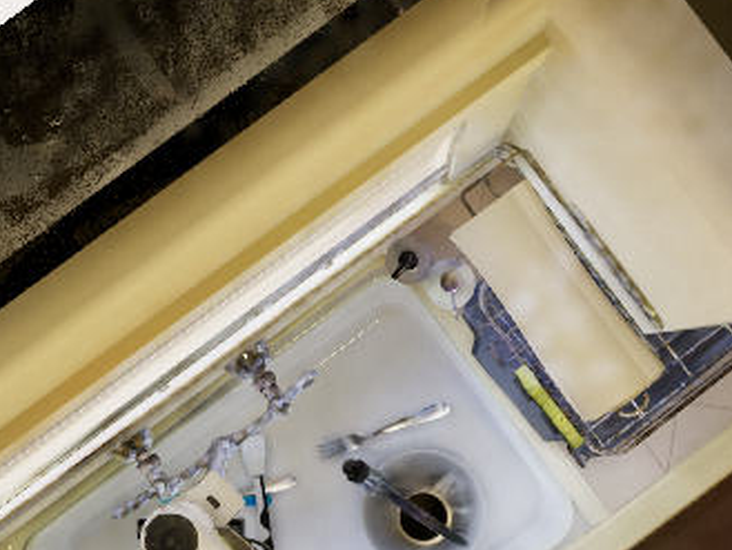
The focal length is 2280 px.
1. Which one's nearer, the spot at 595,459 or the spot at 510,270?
spot at 510,270
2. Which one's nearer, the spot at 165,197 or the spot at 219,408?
spot at 165,197
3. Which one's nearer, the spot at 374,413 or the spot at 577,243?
spot at 577,243
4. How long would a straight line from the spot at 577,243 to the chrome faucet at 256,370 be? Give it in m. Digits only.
0.51
